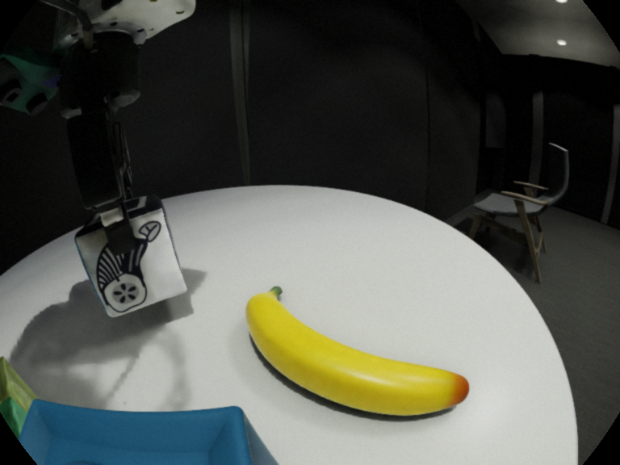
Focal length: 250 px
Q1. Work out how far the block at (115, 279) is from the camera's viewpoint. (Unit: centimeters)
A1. 14.9

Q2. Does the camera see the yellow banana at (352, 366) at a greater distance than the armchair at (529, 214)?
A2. no

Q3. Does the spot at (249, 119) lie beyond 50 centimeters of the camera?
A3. yes

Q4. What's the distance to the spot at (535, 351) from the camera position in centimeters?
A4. 12.2

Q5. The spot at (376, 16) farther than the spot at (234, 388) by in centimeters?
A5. 94.0

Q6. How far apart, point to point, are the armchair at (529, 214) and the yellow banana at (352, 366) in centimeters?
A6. 187.1

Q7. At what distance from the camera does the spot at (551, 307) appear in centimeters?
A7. 96.5

